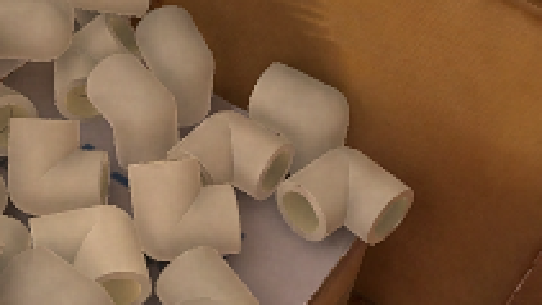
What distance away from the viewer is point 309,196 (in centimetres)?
38.3

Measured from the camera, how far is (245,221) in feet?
1.347

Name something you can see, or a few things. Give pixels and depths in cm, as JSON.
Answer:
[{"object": "pipe elbow", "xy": [227, 157], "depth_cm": 40.1}]

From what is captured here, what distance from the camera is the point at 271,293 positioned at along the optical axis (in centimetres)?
38.3

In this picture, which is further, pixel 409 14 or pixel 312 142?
pixel 312 142

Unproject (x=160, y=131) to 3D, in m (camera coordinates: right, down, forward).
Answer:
(-0.055, -0.010, 0.406)

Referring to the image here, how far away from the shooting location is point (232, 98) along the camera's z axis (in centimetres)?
48.1

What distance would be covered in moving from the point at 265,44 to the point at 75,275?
169mm

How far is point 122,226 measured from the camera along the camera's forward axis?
363 mm

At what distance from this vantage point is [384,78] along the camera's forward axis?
400mm

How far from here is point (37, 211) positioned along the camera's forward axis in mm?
388

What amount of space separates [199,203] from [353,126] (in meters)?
0.102

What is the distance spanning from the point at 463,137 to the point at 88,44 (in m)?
0.198

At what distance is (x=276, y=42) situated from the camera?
42.8 centimetres

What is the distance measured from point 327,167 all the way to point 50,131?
13.1 cm

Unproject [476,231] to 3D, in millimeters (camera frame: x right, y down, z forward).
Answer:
(103, 41, 427)

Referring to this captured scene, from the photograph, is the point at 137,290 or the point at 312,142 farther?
the point at 312,142
